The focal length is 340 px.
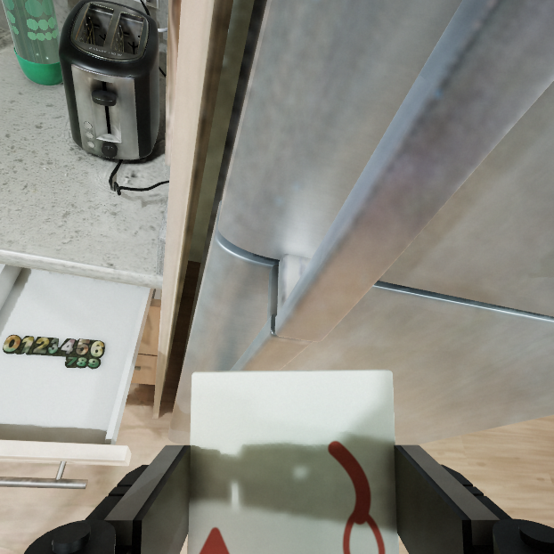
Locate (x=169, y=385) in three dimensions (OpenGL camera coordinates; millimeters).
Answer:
(-411, -414, -1314)

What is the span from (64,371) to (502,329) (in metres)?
0.649

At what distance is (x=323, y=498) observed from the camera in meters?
0.091

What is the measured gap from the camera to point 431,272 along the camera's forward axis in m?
0.281

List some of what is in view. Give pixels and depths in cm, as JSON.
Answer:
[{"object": "black toaster", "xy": [109, 122], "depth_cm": 62.0}, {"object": "power cord", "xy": [118, 188], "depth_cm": 56.9}, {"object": "number magnet", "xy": [80, 356], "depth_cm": 59.9}]

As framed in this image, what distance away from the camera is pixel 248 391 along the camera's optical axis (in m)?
0.094

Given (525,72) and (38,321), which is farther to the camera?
(38,321)

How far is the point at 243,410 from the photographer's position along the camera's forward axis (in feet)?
0.307

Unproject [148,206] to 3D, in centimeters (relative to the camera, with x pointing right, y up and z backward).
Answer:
(-24.8, 13.7, -66.0)

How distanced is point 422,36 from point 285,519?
0.180m

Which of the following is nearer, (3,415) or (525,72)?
(525,72)

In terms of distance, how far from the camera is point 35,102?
27.98 inches

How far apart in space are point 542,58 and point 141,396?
139.3 cm

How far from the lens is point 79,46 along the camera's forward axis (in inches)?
21.35

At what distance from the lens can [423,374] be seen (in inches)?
19.67

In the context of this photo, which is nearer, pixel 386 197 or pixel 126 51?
pixel 386 197

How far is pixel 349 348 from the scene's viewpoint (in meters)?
0.427

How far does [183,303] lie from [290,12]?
1.444 m
